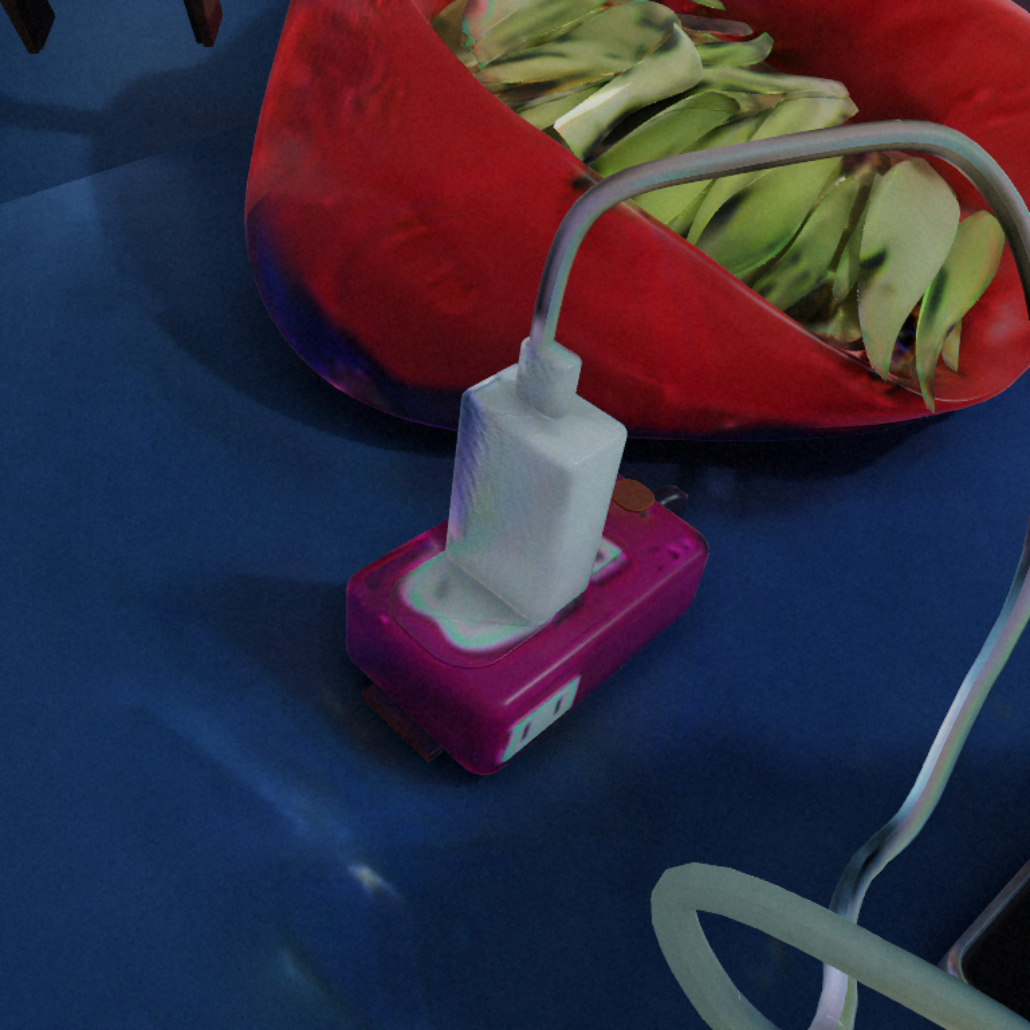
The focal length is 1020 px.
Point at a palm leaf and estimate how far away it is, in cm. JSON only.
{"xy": [899, 234], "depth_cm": 41.6}
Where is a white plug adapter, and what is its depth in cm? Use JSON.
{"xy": [565, 474], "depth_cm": 23.0}
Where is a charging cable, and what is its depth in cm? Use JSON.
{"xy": [782, 920], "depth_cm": 12.0}
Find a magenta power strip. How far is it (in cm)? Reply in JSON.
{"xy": [506, 676], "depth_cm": 25.4}
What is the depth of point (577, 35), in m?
0.45
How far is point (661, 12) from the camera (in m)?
0.50
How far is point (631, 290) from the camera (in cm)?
34.0
